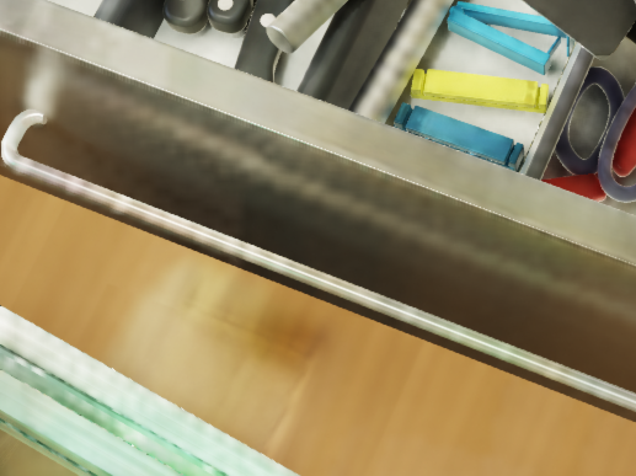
**Work out how long the yellow clip at (x=471, y=87) is.**
6.5 cm.

**I'd like to know the width of the yellow clip at (x=471, y=87).**
1.4 cm.

**What depth does the camera see the blue clip at (x=468, y=27) at?**
108.3 cm.

